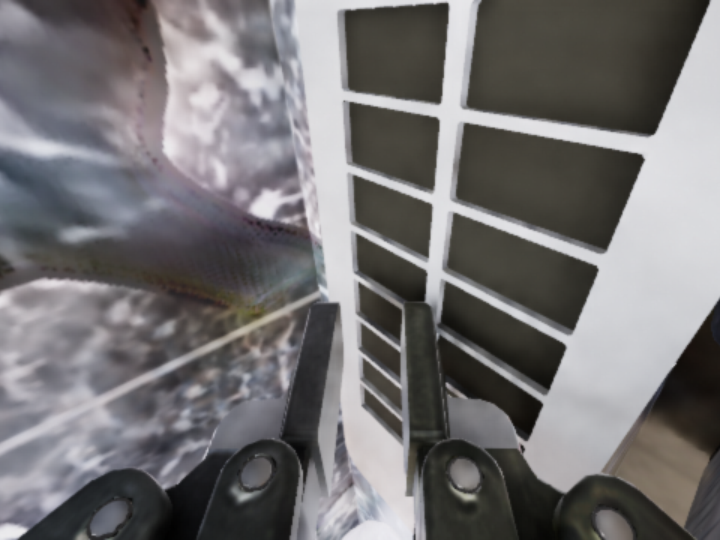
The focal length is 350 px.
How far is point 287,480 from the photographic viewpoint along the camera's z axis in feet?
0.163

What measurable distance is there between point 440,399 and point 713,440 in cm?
122.3

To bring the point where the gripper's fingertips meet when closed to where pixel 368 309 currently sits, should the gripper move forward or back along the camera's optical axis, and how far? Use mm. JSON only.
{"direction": "forward", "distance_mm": 25}

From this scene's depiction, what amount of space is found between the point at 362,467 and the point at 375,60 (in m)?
0.184

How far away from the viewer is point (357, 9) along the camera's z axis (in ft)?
0.241

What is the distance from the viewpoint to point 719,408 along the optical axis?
2.558 ft

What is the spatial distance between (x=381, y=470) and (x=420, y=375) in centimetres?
12.1

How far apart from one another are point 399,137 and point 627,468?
1.429 meters

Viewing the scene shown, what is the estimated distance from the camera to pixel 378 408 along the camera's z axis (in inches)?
5.69

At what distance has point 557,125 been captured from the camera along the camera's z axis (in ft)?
0.163

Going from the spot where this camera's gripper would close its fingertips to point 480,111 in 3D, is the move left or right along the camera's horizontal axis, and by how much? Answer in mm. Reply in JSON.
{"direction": "right", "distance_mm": 17}

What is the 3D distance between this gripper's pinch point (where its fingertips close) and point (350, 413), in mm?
89

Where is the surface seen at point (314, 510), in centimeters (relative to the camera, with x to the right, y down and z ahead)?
(-0.7, 4.2, 6.2)

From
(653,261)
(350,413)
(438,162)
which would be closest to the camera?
(653,261)

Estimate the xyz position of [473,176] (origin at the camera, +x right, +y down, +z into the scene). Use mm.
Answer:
(23, -18, 67)

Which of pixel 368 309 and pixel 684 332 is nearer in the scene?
pixel 684 332

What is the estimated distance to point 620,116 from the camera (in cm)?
4.5

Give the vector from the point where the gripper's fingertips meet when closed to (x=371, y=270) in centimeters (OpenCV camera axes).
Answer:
(0.1, -1.6, 1.5)

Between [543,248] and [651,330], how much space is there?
0.020 metres

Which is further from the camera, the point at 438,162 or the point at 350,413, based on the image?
the point at 350,413

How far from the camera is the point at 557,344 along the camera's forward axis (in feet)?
0.218

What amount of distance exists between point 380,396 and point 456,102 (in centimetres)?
10.8

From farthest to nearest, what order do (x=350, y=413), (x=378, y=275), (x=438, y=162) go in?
(x=350, y=413)
(x=378, y=275)
(x=438, y=162)

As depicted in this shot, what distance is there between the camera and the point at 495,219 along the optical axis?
0.064 m

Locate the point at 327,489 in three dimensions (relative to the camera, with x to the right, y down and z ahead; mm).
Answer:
(-6, 42, 68)

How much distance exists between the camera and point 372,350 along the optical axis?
128 mm

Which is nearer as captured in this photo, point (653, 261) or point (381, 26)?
point (653, 261)
